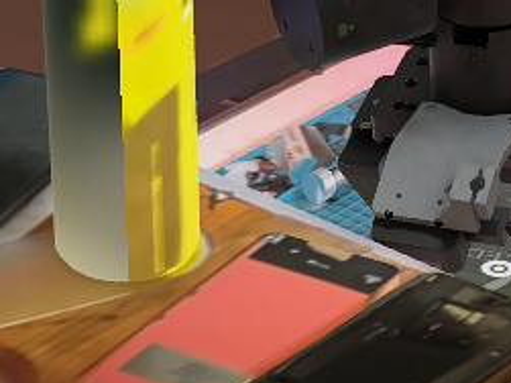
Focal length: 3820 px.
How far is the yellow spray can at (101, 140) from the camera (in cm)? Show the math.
Real size ≈ 6.5 cm
Endpoints: (49, 142), (197, 137)
Size in pixels = √((197 - 49)² + (142 - 137)²) = 148 px
Depth = focal length · real size / size in pixels = 3820 · 6.5 / 148 = 167.8 cm
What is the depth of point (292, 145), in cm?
200.1
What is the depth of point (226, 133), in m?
2.040
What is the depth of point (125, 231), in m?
1.687
